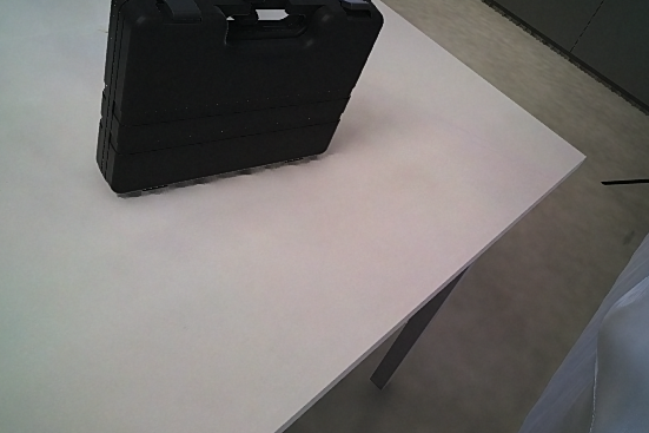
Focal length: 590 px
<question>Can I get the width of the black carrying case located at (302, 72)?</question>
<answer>26.7 cm</answer>
